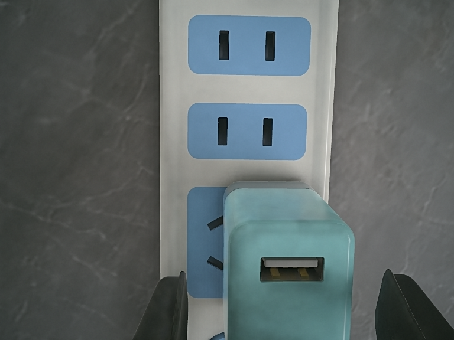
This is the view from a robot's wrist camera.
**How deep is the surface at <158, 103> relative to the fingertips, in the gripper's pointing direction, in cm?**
7.8 cm along the approach axis.

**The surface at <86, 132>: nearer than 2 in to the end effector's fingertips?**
No.

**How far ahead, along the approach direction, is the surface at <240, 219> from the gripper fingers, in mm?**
Something like 8 mm.

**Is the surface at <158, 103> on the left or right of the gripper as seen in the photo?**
I'd say left.

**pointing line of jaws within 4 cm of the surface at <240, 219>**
Yes.

